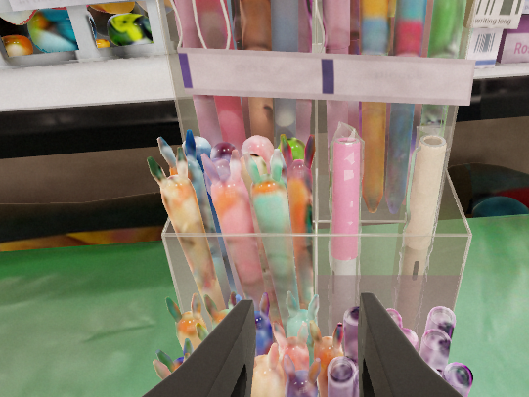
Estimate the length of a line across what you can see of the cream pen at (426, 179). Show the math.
True size ≈ 1.6 cm
Edge pixels: (408, 176), (443, 182)
Size in pixels = √((443 − 408)² + (182 − 176)²) = 36 px
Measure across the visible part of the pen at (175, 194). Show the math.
True size ≈ 1.3 cm
Edge pixels: (162, 199), (194, 188)
Size in pixels = √((194 − 162)² + (199 − 188)²) = 34 px
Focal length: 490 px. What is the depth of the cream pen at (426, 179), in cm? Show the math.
Depth = focal length × true size ÷ size in pixels = 490 × 1.6 ÷ 36 = 21.8 cm
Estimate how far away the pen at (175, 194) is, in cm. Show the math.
Depth = focal length × true size ÷ size in pixels = 490 × 1.3 ÷ 34 = 18.7 cm
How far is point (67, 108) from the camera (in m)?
0.344
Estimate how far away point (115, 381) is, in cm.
34.9
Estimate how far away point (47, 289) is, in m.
0.422
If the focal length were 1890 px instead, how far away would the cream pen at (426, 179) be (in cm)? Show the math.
Depth = focal length × true size ÷ size in pixels = 1890 × 1.6 ÷ 36 = 84.0 cm
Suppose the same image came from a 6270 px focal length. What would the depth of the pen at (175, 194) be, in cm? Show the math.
Depth = focal length × true size ÷ size in pixels = 6270 × 1.3 ÷ 34 = 239.7 cm
